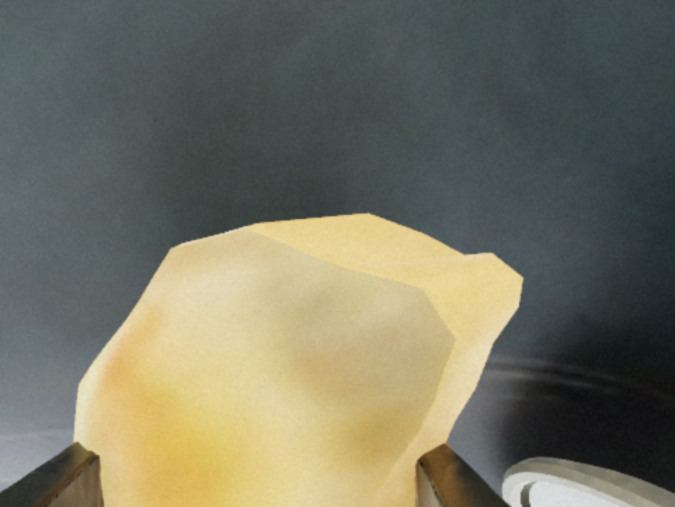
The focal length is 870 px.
> From where the camera is, is the surface at (411, 52) the more distant one compared to the surface at (609, 309)? Answer yes or no.
No.
> how far between the surface at (411, 52) and the surface at (142, 108)
5.1 cm.
> In this picture, how far from the camera is the surface at (142, 108)?
16.0 cm.
> Looking at this photo, what's the depth of the surface at (198, 11)?
15.3 cm.
